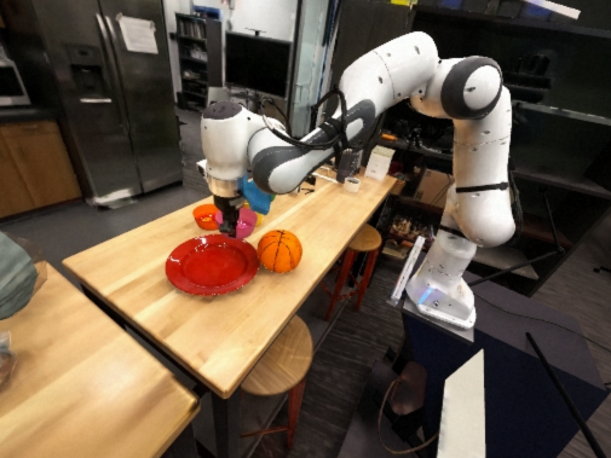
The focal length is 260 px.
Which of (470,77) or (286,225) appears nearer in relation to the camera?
(470,77)

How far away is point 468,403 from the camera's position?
588mm

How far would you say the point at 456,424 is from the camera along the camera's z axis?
1.795ft

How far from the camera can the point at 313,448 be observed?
4.018 ft

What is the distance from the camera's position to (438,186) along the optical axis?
190.8 centimetres

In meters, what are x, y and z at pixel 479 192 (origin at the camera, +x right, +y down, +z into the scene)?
(0.403, -0.084, 0.602)

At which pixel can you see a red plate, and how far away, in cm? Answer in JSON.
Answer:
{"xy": [232, 258], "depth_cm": 81.3}

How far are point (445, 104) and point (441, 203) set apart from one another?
1657 mm

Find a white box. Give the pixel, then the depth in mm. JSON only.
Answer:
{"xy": [380, 162], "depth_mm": 1504}

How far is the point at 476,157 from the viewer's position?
58.3cm

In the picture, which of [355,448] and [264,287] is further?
[355,448]

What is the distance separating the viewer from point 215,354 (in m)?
0.565

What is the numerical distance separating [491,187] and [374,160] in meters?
0.970

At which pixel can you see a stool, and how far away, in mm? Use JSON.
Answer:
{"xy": [359, 243], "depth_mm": 1550}

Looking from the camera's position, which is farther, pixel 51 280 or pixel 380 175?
pixel 380 175

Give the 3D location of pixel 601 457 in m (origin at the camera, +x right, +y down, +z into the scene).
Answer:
(0.517, 0.399, 0.453)

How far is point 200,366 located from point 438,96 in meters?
0.719

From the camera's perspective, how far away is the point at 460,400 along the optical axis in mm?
589

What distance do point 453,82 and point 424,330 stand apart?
2.208ft

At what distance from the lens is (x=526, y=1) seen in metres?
1.336

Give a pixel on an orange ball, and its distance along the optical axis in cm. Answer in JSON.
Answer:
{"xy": [286, 249], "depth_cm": 74.7}
